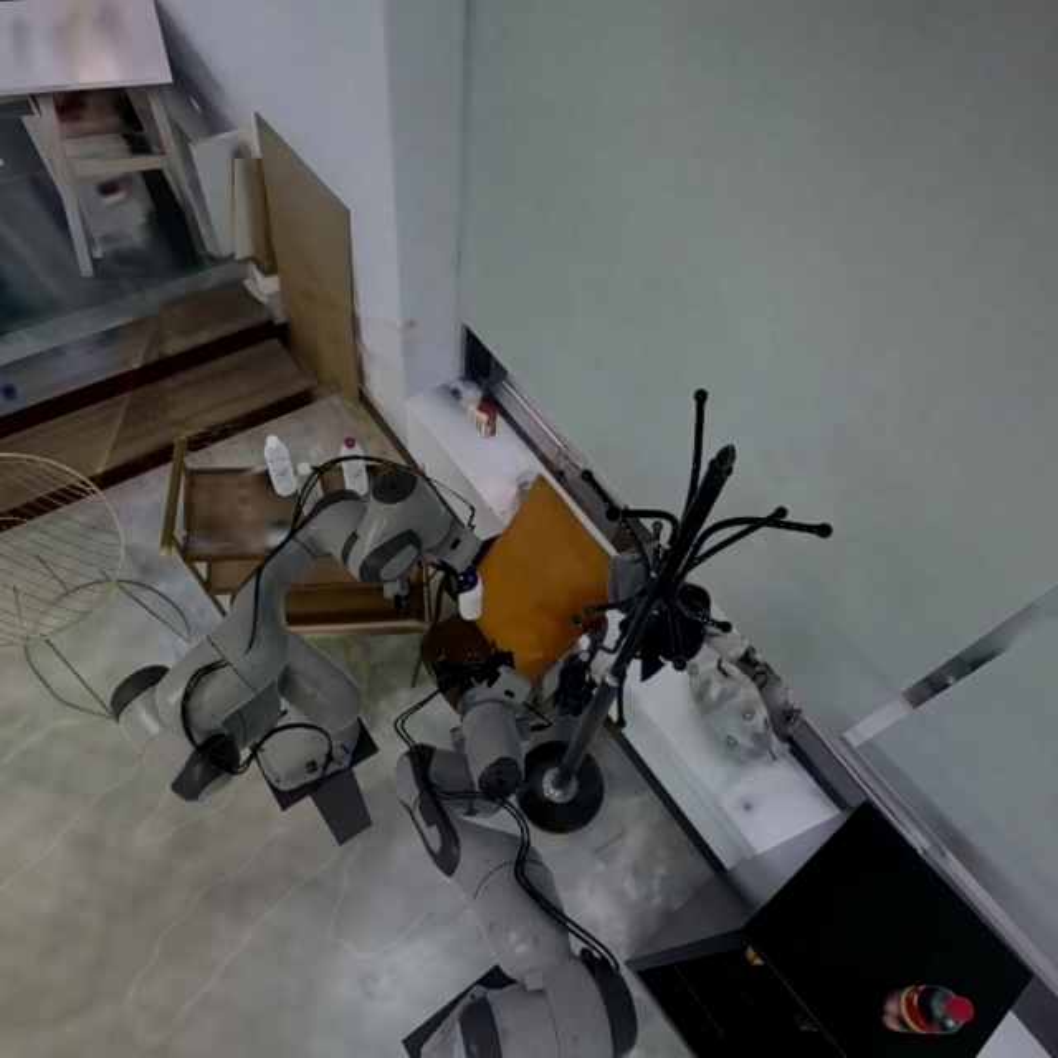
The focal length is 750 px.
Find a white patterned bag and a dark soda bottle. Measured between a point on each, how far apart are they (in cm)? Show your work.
White patterned bag: at (736, 708), depth ≈ 206.8 cm
Dark soda bottle: at (893, 1002), depth ≈ 122.1 cm
Difference across the image ≈ 27.7 cm
Depth difference = 206.8 − 122.1 = 84.7 cm
Straight-line distance = √(difference across the image² + depth difference²) = √(27.7² + 84.7²) = 89.1 cm
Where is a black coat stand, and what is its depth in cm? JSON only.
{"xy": [549, 784], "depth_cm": 244.0}
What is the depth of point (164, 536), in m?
1.944
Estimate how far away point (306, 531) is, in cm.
116.4
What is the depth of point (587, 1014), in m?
0.857
